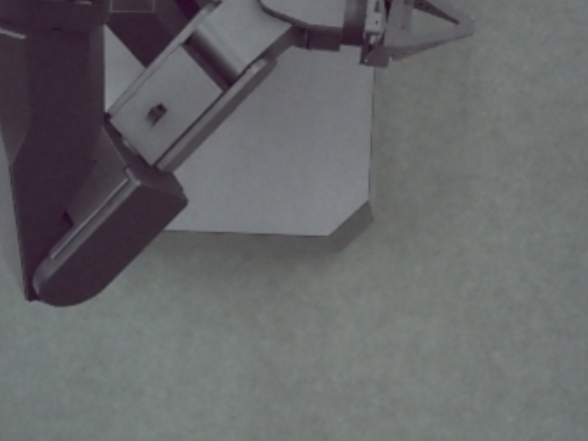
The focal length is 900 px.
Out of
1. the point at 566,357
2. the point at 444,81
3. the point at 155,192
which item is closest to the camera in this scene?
the point at 155,192

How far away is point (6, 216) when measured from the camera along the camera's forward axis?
0.824 meters

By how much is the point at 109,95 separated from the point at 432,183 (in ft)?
1.991

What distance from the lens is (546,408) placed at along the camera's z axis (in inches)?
62.43

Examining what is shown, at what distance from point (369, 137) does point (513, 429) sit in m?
0.592

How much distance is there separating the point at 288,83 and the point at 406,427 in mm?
651

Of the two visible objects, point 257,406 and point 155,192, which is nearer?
point 155,192

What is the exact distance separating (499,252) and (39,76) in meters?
1.127

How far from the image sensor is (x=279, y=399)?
1652 mm

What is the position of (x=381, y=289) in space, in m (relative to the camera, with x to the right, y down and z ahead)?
(0.163, 0.127, 1.660)

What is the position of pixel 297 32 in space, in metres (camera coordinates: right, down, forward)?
(0.003, -0.174, 0.841)

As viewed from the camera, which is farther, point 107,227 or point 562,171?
point 562,171

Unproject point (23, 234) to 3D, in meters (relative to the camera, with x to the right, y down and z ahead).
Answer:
(-0.241, 0.013, 0.804)

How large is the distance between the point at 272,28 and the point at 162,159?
6.17 inches

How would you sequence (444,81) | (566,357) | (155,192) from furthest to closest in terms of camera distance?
(444,81) > (566,357) > (155,192)

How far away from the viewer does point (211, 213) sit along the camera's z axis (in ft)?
4.808

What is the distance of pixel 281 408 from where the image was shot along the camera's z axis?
5.412 feet

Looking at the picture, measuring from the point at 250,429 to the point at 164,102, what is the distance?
3.158ft

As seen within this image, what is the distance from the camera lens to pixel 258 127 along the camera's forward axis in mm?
1478

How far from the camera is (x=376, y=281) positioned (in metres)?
1.663

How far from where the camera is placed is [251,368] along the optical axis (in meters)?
1.669

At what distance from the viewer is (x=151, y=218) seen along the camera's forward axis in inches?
33.58

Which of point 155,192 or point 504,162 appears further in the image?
point 504,162
